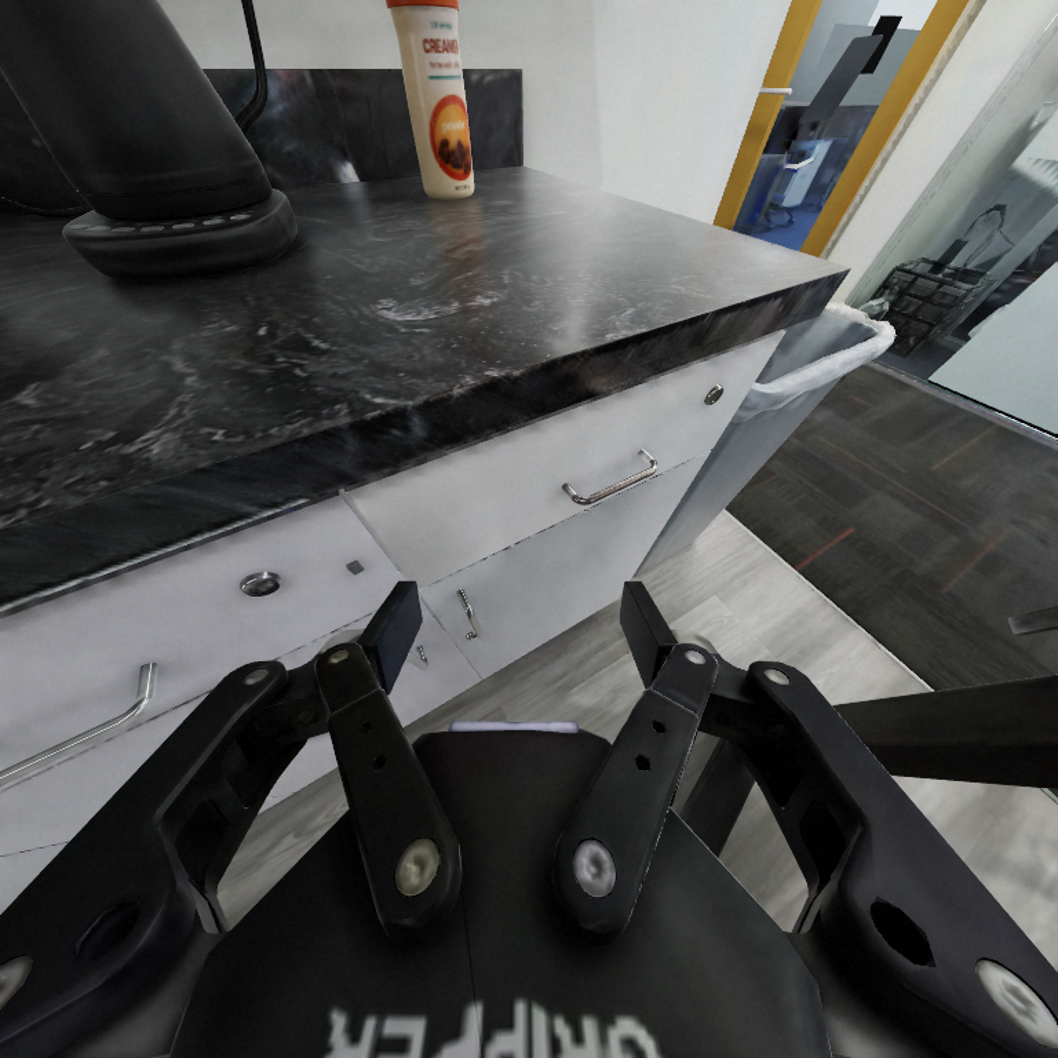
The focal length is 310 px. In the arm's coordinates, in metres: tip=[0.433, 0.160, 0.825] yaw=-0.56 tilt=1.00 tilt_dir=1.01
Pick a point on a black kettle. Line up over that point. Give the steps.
Black kettle: pixel (188, 161)
Going straight down, the gripper lands at: (527, 714)
Offset right in the picture ≈ -0.262 m
Offset up in the picture ≈ 0.315 m
Picture right, in the arm's axes = (cos(yaw), sin(yaw)) = (cos(-0.56), sin(-0.56)) = (0.847, -0.531)
Picture up, in the arm's axes = (-sin(yaw), cos(yaw)) = (0.531, 0.847)
Move = offset right × picture right + offset up × picture up = -0.262 × (0.847, -0.531) + 0.315 × (0.531, 0.847) = (-0.055, 0.406) m
Target = tip + move = (0.433, 0.160) + (-0.055, 0.406) = (0.378, 0.566) m
Length of the move = √((-0.055)² + 0.406²) = 0.410 m
Lined up before moving (within 0.02 m)? 0.410 ≥ 0.02, so no
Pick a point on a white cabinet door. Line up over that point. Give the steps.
White cabinet door: pixel (595, 540)
Going straight down, the gripper lands at: (527, 714)
Offset right in the picture ≈ 0.107 m
Offset up in the picture ≈ 0.195 m
Picture right, in the arm's axes = (cos(yaw), sin(yaw)) = (cos(-0.56), sin(-0.56)) = (0.847, -0.531)
Picture up, in the arm's axes = (-sin(yaw), cos(yaw)) = (0.531, 0.847)
Move = offset right × picture right + offset up × picture up = 0.107 × (0.847, -0.531) + 0.195 × (0.531, 0.847) = (0.194, 0.108) m
Target = tip + move = (0.433, 0.160) + (0.194, 0.108) = (0.627, 0.268) m
Length of the move = √(0.194² + 0.108²) = 0.222 m
Lined up before moving (within 0.02 m)? 0.222 ≥ 0.02, so no
